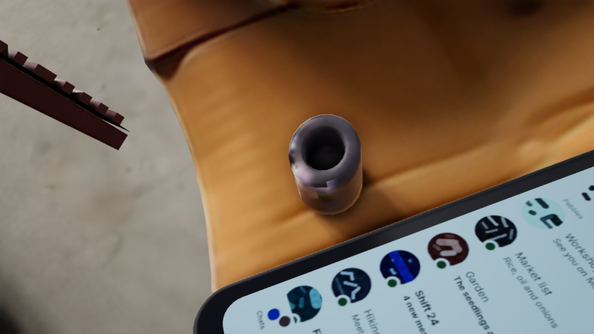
### How big is the socket at x=317, y=169 along its longest side?
3cm

### How wide does the hand have to open to take the socket at x=317, y=169?
2cm

### I'd like the distance from the camera to the socket at x=317, y=169.
16cm

